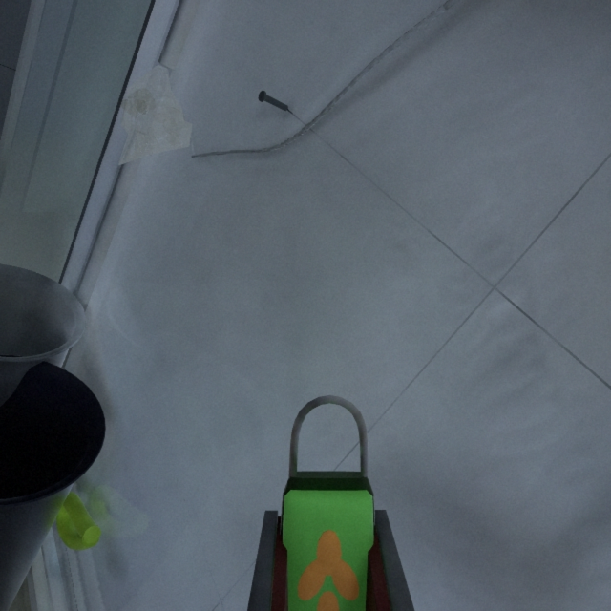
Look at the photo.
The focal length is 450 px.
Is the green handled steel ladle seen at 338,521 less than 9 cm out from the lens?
No
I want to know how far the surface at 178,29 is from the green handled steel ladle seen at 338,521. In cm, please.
Close to 74 cm.
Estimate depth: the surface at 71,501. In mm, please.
About 764 mm.
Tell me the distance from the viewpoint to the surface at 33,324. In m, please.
Roughly 0.89 m.
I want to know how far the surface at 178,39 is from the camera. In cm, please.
Roughly 67 cm.
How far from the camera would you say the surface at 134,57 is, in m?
Maybe 0.75 m.
